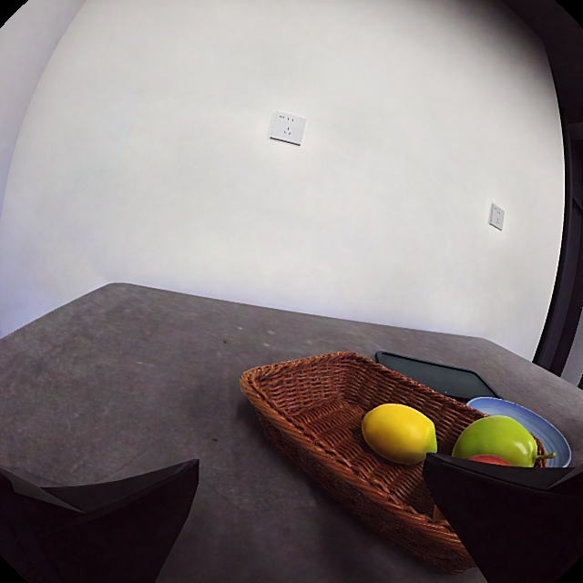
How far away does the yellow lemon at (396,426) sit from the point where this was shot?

The depth is 20.4 cm.

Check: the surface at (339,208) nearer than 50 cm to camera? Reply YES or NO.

NO

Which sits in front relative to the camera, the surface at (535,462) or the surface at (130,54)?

The surface at (535,462) is nearer.

